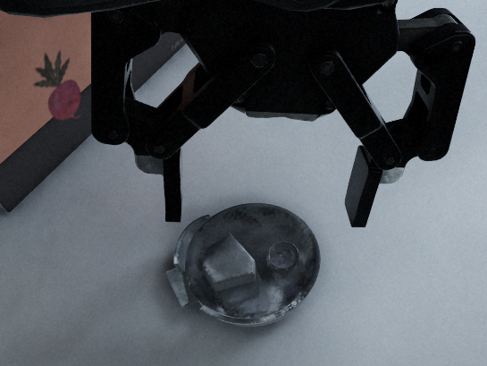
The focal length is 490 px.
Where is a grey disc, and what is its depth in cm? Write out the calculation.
Location: (241, 242)
Opposite edges: (177, 239), (313, 285)
Size in the image = sqrt((313 - 177)**2 + (285 - 239)**2) = 144 px
Actual size ~ 8.7 cm
Distance from the camera = focal length * actual size / size in the image = 490 * 8.7 / 144 = 29.6 cm
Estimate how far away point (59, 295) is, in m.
0.297
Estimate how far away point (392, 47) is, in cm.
18.7
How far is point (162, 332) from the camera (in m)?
0.288
